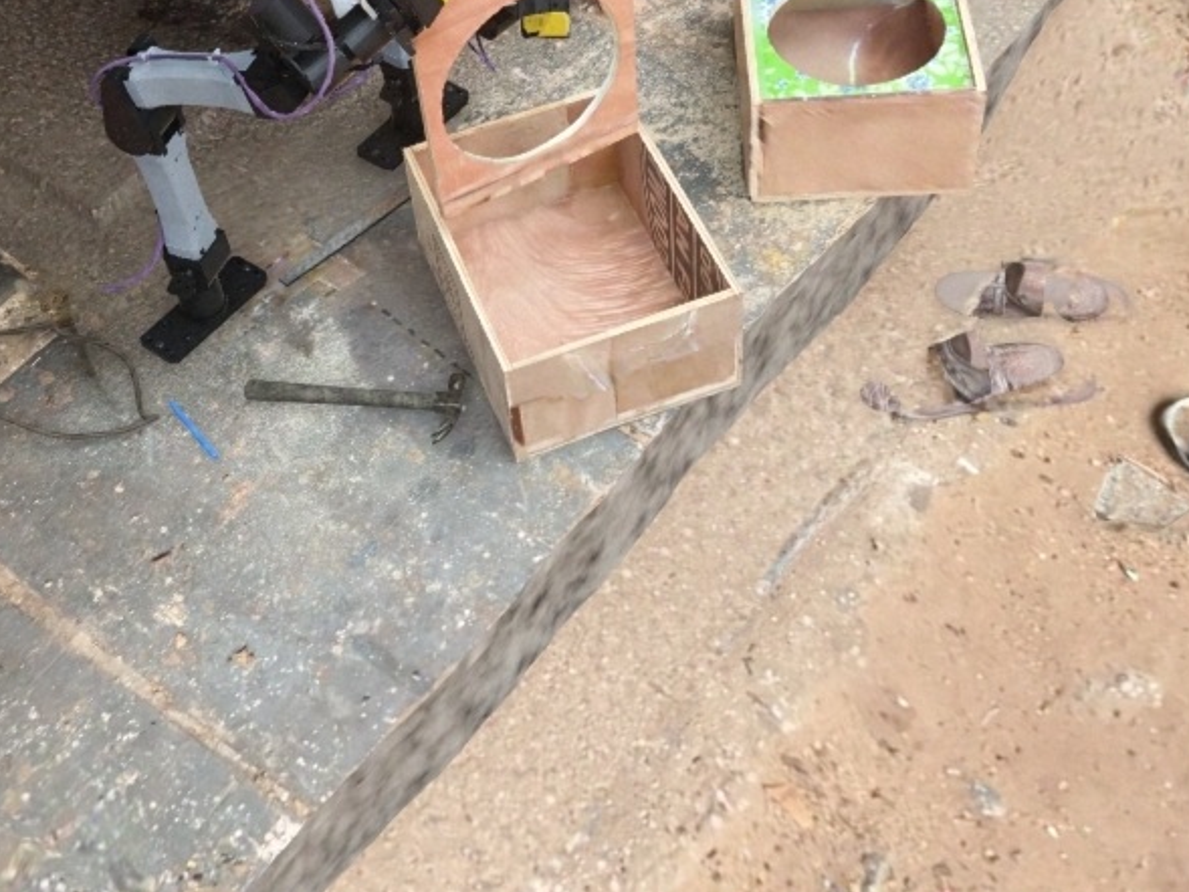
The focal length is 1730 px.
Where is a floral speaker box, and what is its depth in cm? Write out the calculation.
Pixel: (852, 118)
Edges: (737, 61), (976, 45)
Apparent size = sqrt((976 - 737)**2 + (61 - 45)**2) = 240 px
Real size ~ 33.8 cm
Distance from the camera = focal length * real size / apparent size = 1730 * 33.8 / 240 = 243.6 cm
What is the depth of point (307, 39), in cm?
191.9
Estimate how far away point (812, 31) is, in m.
2.724
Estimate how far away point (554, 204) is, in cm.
253.8
